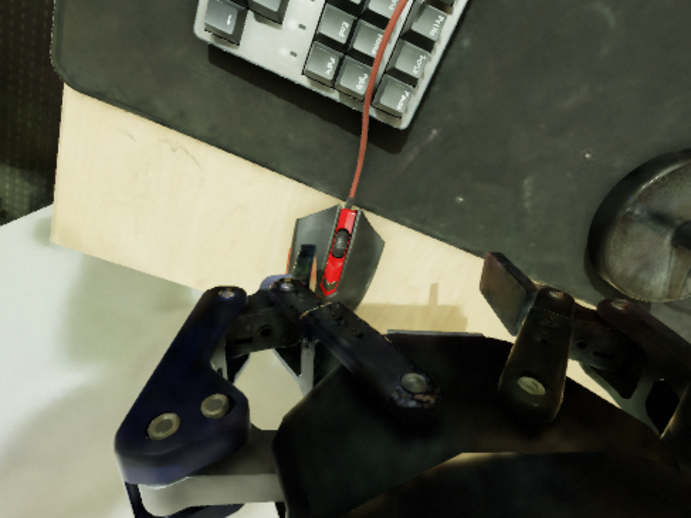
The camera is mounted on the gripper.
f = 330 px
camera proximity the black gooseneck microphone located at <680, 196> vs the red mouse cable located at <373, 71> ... The red mouse cable
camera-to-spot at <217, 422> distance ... 6.9 centimeters
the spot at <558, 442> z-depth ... 7.1 centimeters
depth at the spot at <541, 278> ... 28.1 centimeters
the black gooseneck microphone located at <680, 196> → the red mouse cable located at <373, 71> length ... 23.1 centimeters
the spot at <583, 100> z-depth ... 21.2 centimeters
